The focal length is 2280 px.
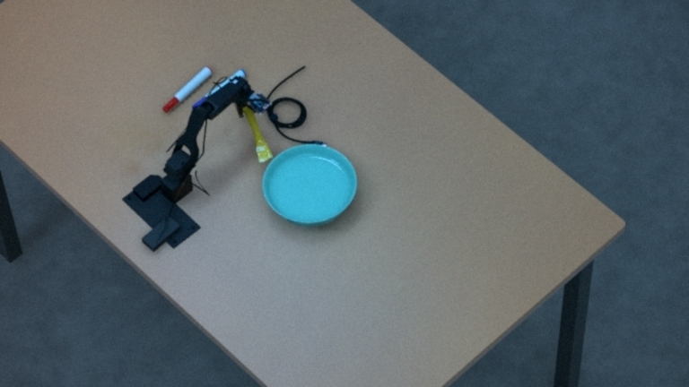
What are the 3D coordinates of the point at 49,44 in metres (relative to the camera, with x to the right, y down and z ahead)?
(-0.613, -0.311, 4.754)

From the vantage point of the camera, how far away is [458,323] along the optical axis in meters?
4.360

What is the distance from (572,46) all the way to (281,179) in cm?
136.6

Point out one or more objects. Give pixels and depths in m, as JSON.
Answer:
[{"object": "red-capped white marker", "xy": [202, 74], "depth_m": 4.677}, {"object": "turquoise bowl", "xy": [301, 191], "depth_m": 4.505}, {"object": "yellow packet", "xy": [260, 143], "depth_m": 4.546}, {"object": "coiled black cable", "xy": [274, 117], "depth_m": 4.621}]

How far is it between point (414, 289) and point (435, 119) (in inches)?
15.91

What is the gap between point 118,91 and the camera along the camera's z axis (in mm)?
4682

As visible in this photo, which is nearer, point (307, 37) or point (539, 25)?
point (307, 37)

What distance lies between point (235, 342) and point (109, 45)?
0.768m

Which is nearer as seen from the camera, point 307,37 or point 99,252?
point 307,37

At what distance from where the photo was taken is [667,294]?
5.253 m

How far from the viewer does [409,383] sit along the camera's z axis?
4291 mm

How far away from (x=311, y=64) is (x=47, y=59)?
1.802 feet

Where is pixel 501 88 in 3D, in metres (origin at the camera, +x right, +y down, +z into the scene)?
(0.383, -0.258, 5.586)

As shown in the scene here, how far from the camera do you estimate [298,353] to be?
433.3cm

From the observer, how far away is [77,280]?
17.434 ft

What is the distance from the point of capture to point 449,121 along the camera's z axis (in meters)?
4.620

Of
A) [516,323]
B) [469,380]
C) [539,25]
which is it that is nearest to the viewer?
[516,323]

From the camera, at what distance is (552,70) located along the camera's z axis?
5612mm
